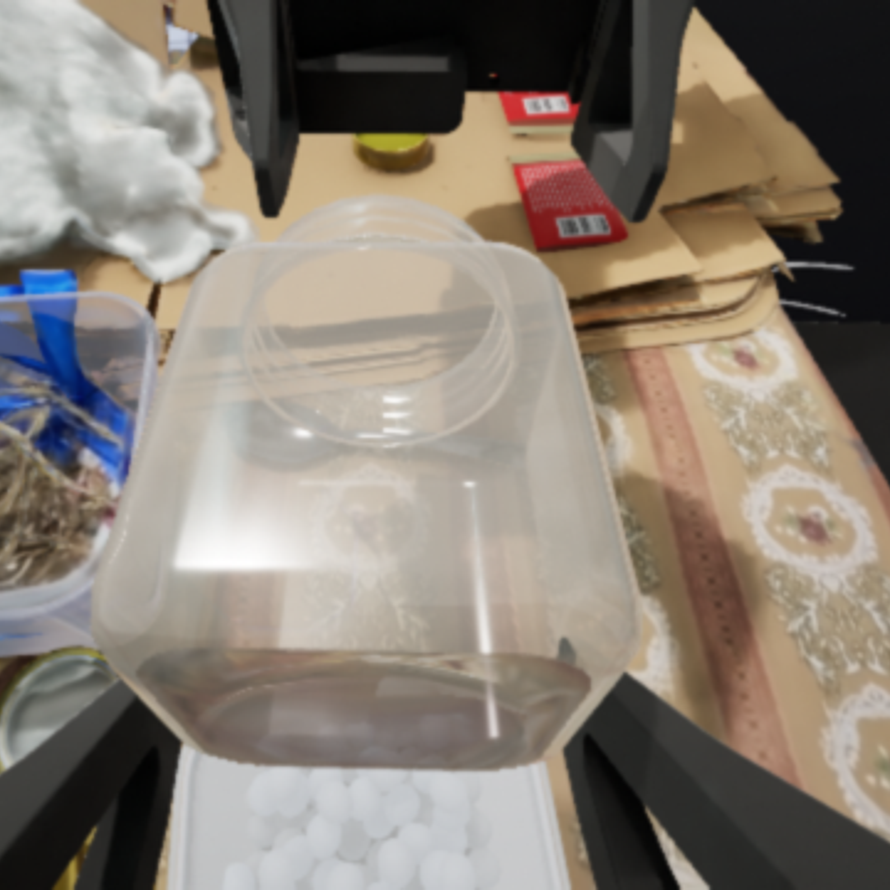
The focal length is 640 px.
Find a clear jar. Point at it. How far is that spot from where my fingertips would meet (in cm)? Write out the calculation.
Where the fingertips would meet: at (370, 670), depth ~ 10.7 cm
Clear jar: at (307, 483), depth ~ 7.0 cm
Forward = object depth - fingertip depth = 7.0 - 10.7 = -3.7 cm
Right of the fingertips ~ -0.7 cm
Down from the fingertips ~ -3.3 cm
Straight-line distance = sqrt(forward**2 + right**2 + down**2) = sqrt((-3.7)**2 + (-0.7)**2 + (-3.3)**2) = 5.0 cm
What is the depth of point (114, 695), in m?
0.085
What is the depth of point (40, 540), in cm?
28.9
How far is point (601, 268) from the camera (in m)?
0.400
